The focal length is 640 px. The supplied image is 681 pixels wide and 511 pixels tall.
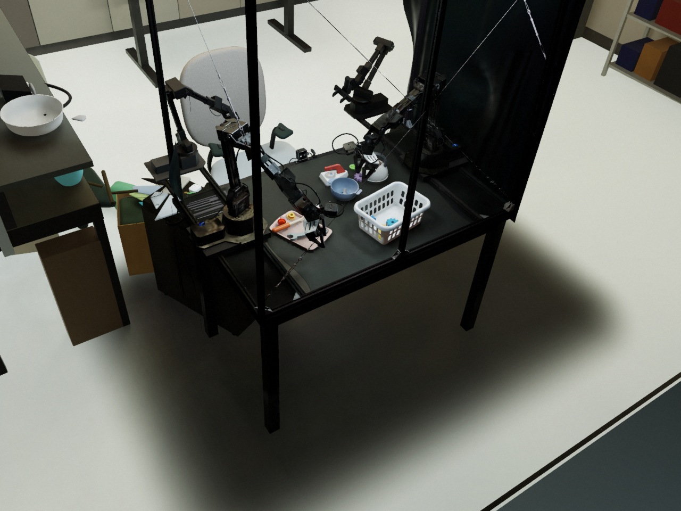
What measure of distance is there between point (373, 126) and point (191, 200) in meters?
0.816

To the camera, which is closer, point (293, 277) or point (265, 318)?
point (265, 318)

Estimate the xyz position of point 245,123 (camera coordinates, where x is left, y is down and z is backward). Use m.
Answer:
(0.330, -0.457, -2.195)

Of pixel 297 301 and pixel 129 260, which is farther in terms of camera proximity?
pixel 129 260

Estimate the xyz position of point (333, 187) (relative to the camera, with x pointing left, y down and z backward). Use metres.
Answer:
(0.031, -0.290, -2.719)

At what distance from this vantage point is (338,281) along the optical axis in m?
2.321

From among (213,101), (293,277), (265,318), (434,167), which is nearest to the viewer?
(265,318)

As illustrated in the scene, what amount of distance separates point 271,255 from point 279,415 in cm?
72.4

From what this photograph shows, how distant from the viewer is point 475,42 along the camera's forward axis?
8.501ft

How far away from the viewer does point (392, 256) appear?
2.423 metres

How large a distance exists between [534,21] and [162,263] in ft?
6.418

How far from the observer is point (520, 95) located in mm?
2454

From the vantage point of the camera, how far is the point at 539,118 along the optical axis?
2427mm

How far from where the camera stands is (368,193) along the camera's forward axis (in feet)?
9.000

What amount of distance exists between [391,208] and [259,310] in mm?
810

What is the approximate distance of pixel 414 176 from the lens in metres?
2.174

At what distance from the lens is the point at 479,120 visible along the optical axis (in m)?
2.772
